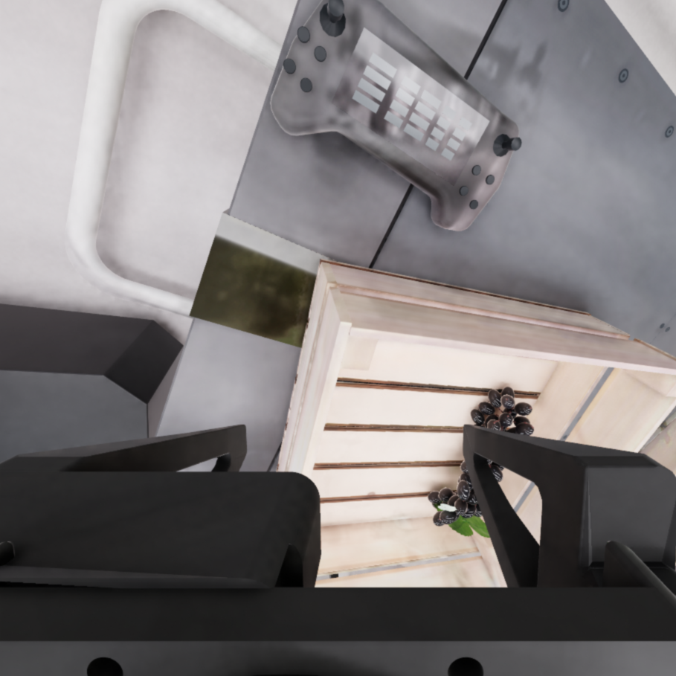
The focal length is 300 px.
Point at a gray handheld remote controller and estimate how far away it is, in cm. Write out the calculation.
Location: (462, 155)
Edge pixels: (294, 37), (496, 191)
Size in the image = sqrt((496 - 294)**2 + (191 - 37)**2) = 254 px
Physical size ~ 19.6 cm
Distance = focal length * physical size / size in the image = 300 * 19.6 / 254 = 23.1 cm
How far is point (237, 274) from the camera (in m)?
0.285
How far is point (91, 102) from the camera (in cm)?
49.0
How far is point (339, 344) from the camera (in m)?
0.184
